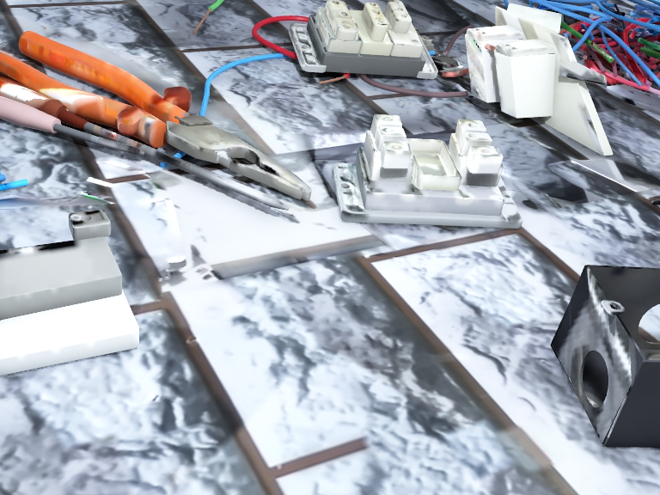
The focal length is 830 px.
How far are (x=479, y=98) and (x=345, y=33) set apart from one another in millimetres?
95

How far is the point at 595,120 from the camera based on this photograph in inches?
19.58

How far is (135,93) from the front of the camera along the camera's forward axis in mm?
468

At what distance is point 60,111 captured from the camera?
44.4cm

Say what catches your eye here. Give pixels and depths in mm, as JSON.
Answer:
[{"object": "cream socket", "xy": [398, 55], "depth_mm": 552}, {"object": "pink handled screwdriver", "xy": [25, 117], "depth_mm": 436}, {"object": "orange handled pliers", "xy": [202, 138], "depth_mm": 433}, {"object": "white socket", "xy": [404, 195], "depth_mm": 405}]

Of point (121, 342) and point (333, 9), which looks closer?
point (121, 342)

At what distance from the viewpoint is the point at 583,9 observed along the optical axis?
630 millimetres

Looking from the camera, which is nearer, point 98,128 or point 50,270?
point 50,270

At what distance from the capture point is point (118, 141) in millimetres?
433

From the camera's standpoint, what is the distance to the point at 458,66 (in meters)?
0.58

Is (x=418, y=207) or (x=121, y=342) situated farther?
(x=418, y=207)

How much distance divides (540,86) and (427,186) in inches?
5.55

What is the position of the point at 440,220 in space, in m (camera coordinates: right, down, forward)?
(0.054, -0.013, 0.410)

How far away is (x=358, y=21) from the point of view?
1.819ft

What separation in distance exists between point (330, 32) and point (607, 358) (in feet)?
1.03

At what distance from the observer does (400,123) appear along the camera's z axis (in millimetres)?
424

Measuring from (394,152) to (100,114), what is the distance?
0.16 metres

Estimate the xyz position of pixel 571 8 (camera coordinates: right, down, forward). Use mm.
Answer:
(185, -183, 635)
